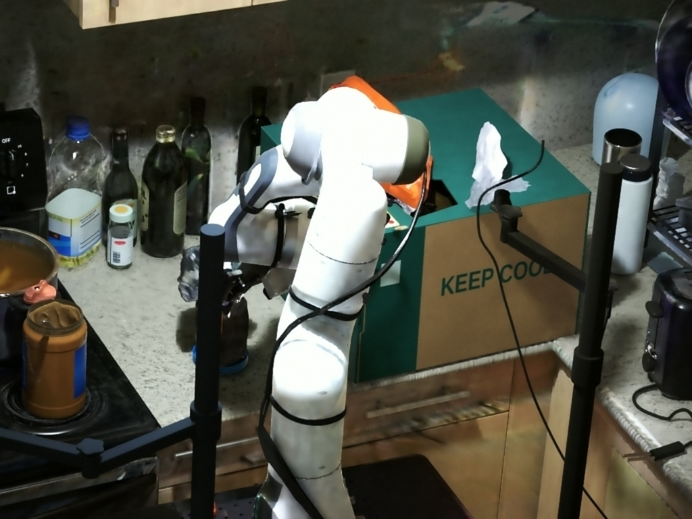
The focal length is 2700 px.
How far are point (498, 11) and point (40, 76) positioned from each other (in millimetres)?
924

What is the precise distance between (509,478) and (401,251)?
1.173 m

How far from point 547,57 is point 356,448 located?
3.161 feet

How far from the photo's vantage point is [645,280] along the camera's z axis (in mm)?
4994

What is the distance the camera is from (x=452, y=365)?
15.491ft

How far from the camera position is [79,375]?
14.362ft

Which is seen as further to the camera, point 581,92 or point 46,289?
point 581,92

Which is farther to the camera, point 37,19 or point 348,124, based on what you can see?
point 37,19

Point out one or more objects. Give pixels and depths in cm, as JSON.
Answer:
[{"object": "clear plastic bottle", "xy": [80, 173], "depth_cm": 480.5}, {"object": "olive oil bottle", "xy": [170, 215], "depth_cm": 490.2}]

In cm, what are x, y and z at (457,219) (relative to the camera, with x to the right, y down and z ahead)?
(18.9, -6.7, 456.9)

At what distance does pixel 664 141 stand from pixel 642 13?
0.841 ft

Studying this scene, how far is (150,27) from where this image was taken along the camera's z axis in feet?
15.879

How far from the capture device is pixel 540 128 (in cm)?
535.2

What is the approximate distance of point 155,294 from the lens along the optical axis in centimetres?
484.5

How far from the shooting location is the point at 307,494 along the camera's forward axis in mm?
4093

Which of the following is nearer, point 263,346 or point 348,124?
point 348,124

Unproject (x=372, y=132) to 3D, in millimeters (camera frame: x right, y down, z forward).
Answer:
(38, -183, 3898)

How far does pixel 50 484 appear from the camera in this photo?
171.12 inches
